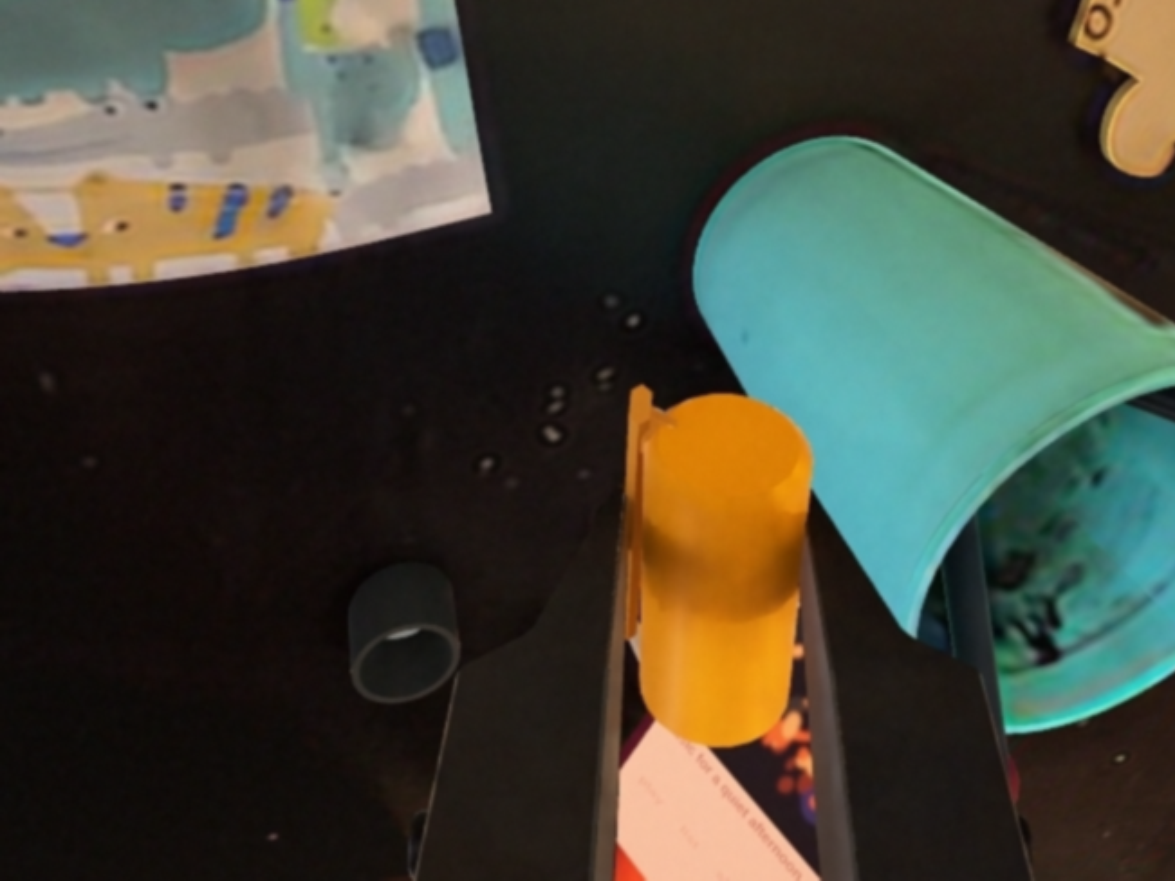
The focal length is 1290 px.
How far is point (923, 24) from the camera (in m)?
0.26
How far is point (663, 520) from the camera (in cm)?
12.5
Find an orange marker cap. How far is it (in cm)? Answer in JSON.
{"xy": [703, 533], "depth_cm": 12.2}
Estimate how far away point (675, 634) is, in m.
0.14
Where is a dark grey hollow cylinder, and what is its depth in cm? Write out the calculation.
Position in the image: (410, 659)
Opposite edges: (400, 563), (407, 700)
Size in pixels = √((407 − 400)² + (700 − 563)²) = 137 px
Physical size ≈ 3.1 cm
Distance = focal length × physical size / size in pixels = 1290 × 3.1 / 137 = 29.2 cm
